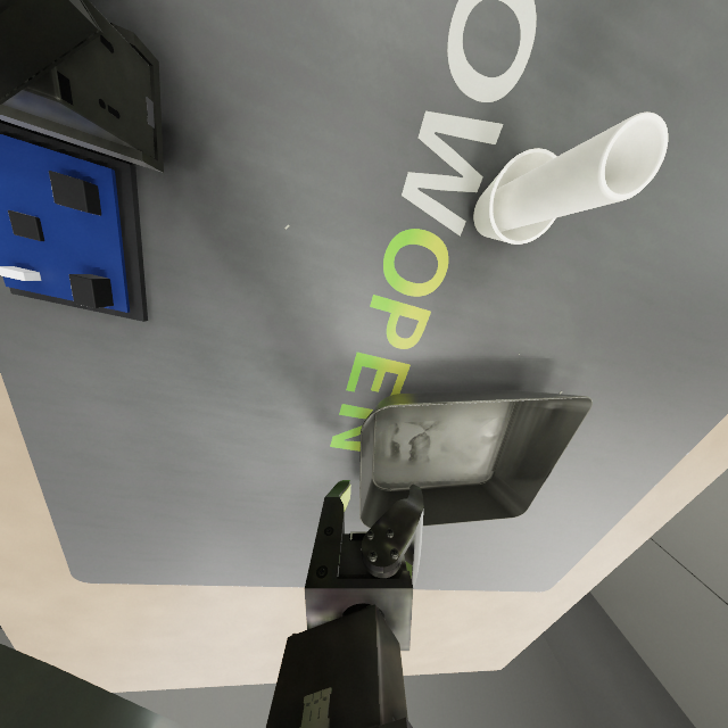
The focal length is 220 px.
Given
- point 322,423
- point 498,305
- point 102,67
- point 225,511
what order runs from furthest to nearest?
point 225,511 > point 322,423 > point 498,305 > point 102,67

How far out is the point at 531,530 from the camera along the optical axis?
0.250 metres

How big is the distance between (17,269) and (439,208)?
0.210m

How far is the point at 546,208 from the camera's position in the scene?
86 mm

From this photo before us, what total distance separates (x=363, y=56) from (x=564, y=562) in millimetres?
506

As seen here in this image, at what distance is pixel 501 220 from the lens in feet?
0.357

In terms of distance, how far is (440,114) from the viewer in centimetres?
10.7

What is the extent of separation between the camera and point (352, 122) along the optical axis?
105 millimetres

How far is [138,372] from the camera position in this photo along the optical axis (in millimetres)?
140

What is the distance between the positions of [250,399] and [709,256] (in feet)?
1.061

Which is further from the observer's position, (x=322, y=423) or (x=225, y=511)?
(x=225, y=511)

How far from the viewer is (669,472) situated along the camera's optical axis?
0.237 meters

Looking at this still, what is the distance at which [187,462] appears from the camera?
0.557 feet

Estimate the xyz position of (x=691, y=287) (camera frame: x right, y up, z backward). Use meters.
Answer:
(0.228, 0.054, -0.154)

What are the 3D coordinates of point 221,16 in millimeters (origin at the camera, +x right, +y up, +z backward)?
(-57, 140, -89)

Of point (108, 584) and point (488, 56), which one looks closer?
point (488, 56)

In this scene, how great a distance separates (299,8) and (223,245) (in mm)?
99
